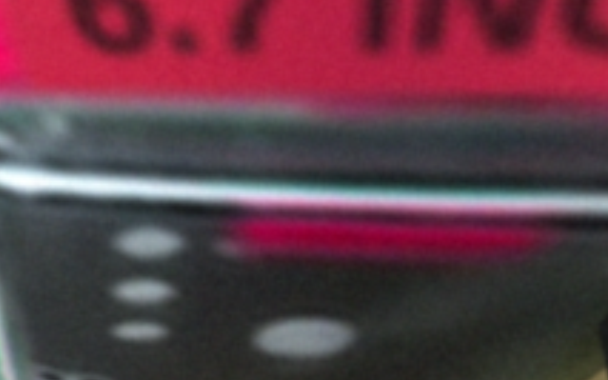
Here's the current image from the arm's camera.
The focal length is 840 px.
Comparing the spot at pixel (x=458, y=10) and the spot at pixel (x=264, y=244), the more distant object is the spot at pixel (x=264, y=244).
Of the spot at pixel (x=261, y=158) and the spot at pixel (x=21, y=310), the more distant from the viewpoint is the spot at pixel (x=21, y=310).
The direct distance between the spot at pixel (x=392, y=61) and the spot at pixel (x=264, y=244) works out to 33 millimeters.
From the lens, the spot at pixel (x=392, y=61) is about 68 millimeters away.
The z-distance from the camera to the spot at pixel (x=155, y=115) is 77 millimeters.
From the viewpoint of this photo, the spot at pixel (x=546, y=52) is 66 millimeters away.
